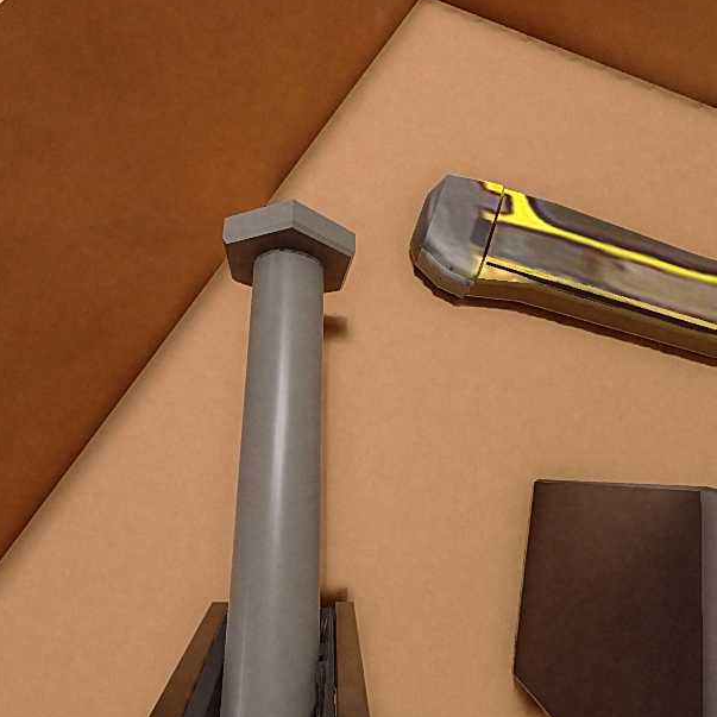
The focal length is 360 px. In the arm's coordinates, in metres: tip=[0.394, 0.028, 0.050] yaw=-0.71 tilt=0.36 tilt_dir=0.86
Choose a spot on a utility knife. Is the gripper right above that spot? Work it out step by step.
Utility knife: pixel (528, 246)
Going straight down, the gripper lands at: (294, 609)
Gap right in the picture: about 0.072 m
Gap up in the picture: about 0.102 m
Picture right, in the arm's axes = (cos(yaw), sin(yaw)) = (cos(-0.71), sin(-0.71)) = (0.758, -0.652)
Picture up, in the arm's axes = (-sin(yaw), cos(yaw)) = (0.652, 0.758)
Move = gap right * picture right + gap up * picture up = 0.072 * (0.758, -0.652) + 0.102 * (0.652, 0.758) = (0.121, 0.030) m
Goal = tip + move = (0.394, 0.028) + (0.121, 0.030) = (0.515, 0.058) m
Length of the move = sqrt(0.121^2 + 0.030^2) = 0.125 m
Lined up (within 0.02 m)? 0.125 >= 0.02, so no
